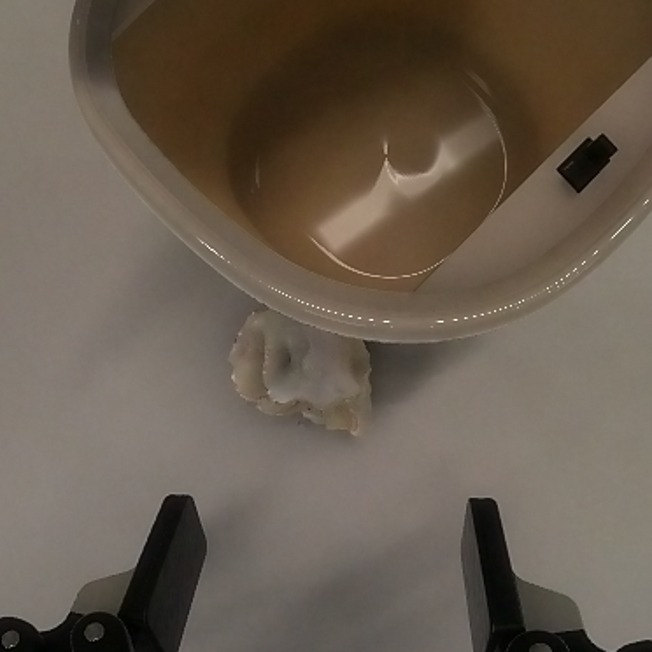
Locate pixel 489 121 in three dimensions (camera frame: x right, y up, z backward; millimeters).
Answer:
(71, 92, -216)

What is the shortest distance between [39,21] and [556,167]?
0.951 feet

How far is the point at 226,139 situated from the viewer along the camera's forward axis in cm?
21.4

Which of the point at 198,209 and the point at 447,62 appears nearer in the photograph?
the point at 198,209

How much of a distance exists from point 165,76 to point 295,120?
84 millimetres

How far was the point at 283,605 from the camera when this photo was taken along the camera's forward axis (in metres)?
0.240

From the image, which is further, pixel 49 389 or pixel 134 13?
pixel 49 389

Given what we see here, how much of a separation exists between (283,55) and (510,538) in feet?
0.804

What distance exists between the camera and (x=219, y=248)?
92 millimetres

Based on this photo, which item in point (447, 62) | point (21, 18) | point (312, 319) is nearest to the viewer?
point (312, 319)

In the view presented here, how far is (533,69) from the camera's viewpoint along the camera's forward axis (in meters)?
0.180

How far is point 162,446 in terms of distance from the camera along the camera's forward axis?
0.791 feet

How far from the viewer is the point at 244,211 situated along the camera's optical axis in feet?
0.717

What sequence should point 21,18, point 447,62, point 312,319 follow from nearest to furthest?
point 312,319 → point 447,62 → point 21,18

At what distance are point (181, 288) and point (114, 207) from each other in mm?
53

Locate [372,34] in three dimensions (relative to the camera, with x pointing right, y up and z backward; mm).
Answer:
(18, 133, -217)

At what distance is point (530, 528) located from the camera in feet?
0.746

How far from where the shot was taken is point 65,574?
0.251 m

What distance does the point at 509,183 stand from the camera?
0.217 meters

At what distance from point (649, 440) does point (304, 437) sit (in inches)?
6.57

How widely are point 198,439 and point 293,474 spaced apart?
0.047 m

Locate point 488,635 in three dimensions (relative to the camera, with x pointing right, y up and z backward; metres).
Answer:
(0.030, -0.059, -0.085)
